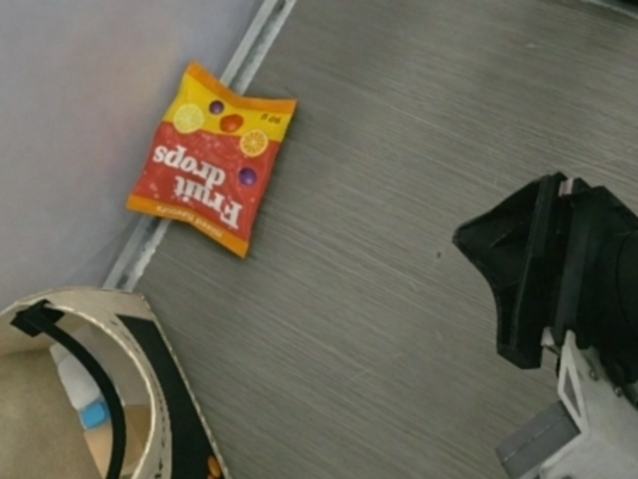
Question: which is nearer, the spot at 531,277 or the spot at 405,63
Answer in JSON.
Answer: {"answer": "spot at 531,277"}

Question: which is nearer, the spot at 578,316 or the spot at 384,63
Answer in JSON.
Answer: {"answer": "spot at 578,316"}

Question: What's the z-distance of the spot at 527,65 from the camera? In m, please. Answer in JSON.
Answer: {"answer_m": 0.637}

